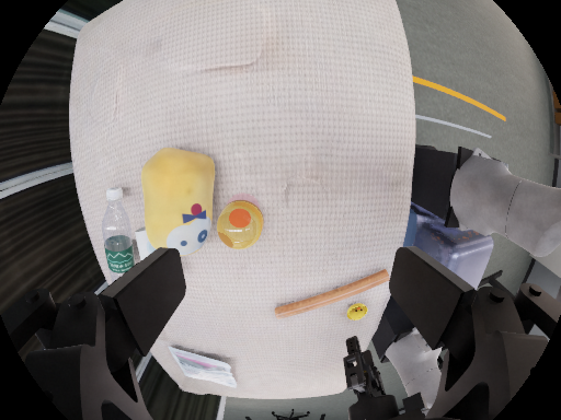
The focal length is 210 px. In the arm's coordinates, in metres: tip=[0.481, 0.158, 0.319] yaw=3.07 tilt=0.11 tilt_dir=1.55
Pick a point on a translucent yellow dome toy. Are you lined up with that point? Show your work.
Translucent yellow dome toy: pixel (241, 223)
Spot straight below the gripper: (281, 173)
Offset right in the picture ~ -0.056 m
Offset up in the picture ~ -0.060 m
Picture right, in the arm's axes = (cos(yaw), sin(yaw)) = (cos(3.07), sin(3.07)) = (-0.997, 0.072)
Picture up, in the arm's axes = (-sin(yaw), cos(yaw)) = (-0.072, -0.997)
Move = offset right * picture right + offset up * picture up = -0.056 * (-0.997, 0.072) + (-0.060) * (-0.072, -0.997) = (0.060, 0.056) m
Target = tip + move = (0.481, 0.158) + (0.060, 0.056) = (0.541, 0.214) m
Distance to move = sqrt(0.060**2 + 0.056**2) = 0.082 m
Lined up (within 0.02 m)? 0.082 >= 0.02, so no
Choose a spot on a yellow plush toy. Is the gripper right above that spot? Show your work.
Yellow plush toy: pixel (192, 173)
Spot straight below the gripper: (281, 173)
Offset right in the picture ~ -0.120 m
Offset up in the picture ~ 0.011 m
Picture right, in the arm's axes = (cos(yaw), sin(yaw)) = (cos(3.07), sin(3.07)) = (-0.997, 0.072)
Picture up, in the arm's axes = (-sin(yaw), cos(yaw)) = (-0.072, -0.997)
Move = offset right * picture right + offset up * picture up = -0.120 * (-0.997, 0.072) + 0.011 * (-0.072, -0.997) = (0.119, -0.020) m
Target = tip + move = (0.481, 0.158) + (0.119, -0.020) = (0.600, 0.138) m
Distance to move = sqrt(0.119**2 + (-0.020)**2) = 0.121 m
Lined up (within 0.02 m)? 0.121 >= 0.02, so no
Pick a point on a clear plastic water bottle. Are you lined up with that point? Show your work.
Clear plastic water bottle: pixel (112, 222)
Spot straight below the gripper: (281, 173)
Offset right in the picture ~ -0.296 m
Offset up in the picture ~ -0.062 m
Picture right, in the arm's axes = (cos(yaw), sin(yaw)) = (cos(3.07), sin(3.07)) = (-0.997, 0.072)
Picture up, in the arm's axes = (-sin(yaw), cos(yaw)) = (-0.072, -0.997)
Move = offset right * picture right + offset up * picture up = -0.296 * (-0.997, 0.072) + (-0.062) * (-0.072, -0.997) = (0.300, 0.041) m
Target = tip + move = (0.481, 0.158) + (0.300, 0.041) = (0.781, 0.199) m
Distance to move = sqrt(0.300**2 + 0.041**2) = 0.303 m
Lined up (within 0.02 m)? 0.303 >= 0.02, so no
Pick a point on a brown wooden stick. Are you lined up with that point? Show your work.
Brown wooden stick: pixel (301, 307)
Spot straight below the gripper: (281, 173)
Offset right in the picture ~ 0.039 m
Offset up in the picture ~ -0.250 m
Picture right, in the arm's axes = (cos(yaw), sin(yaw)) = (cos(3.07), sin(3.07)) = (-0.997, 0.072)
Picture up, in the arm's axes = (-sin(yaw), cos(yaw)) = (-0.072, -0.997)
Move = offset right * picture right + offset up * picture up = 0.039 * (-0.997, 0.072) + (-0.250) * (-0.072, -0.997) = (-0.021, 0.252) m
Target = tip + move = (0.481, 0.158) + (-0.021, 0.252) = (0.460, 0.410) m
Distance to move = sqrt((-0.021)**2 + 0.252**2) = 0.253 m
Lined up (within 0.02 m)? 0.253 >= 0.02, so no
